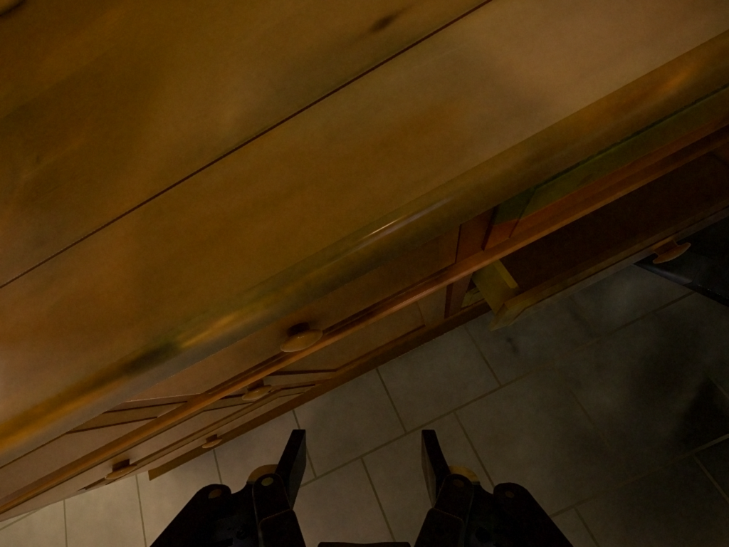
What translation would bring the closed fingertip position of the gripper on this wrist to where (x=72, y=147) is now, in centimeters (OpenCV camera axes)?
(-19.0, -17.9, 2.2)

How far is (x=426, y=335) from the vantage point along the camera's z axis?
876 millimetres

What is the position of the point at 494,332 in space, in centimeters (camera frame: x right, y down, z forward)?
(38.3, 17.3, 88.8)

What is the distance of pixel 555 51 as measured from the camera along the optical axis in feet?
0.434

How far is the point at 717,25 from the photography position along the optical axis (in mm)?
119

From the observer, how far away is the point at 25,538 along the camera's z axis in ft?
3.429

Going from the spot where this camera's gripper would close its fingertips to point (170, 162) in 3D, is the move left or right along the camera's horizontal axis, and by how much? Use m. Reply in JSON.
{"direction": "left", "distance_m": 0.109}

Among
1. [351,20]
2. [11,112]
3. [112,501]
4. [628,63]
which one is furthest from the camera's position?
[112,501]

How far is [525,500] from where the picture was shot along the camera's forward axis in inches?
4.42

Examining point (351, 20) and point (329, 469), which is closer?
point (351, 20)

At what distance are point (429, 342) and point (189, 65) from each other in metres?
0.864

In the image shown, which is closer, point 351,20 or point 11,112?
point 351,20

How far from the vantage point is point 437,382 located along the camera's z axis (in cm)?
88.4

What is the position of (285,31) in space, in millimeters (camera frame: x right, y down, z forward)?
(-47, -144, 180)

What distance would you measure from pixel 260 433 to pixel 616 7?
1129mm

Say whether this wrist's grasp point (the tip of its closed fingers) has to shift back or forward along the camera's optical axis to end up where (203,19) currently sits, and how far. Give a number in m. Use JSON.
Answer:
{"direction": "forward", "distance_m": 0.030}

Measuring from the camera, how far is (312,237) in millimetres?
134

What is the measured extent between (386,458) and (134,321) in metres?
0.891

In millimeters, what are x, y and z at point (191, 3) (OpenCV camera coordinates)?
(-122, -190, 213)

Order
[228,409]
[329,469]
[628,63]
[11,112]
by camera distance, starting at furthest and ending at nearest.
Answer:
1. [329,469]
2. [228,409]
3. [11,112]
4. [628,63]

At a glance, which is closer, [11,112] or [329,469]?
[11,112]

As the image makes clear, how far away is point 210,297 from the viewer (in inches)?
5.41

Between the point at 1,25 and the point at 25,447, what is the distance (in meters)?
0.373

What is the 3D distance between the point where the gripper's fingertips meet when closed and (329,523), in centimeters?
90.7

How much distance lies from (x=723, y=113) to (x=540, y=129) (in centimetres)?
34.0

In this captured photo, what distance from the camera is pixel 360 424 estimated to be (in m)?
0.900

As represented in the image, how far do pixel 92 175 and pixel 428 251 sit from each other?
0.833 feet
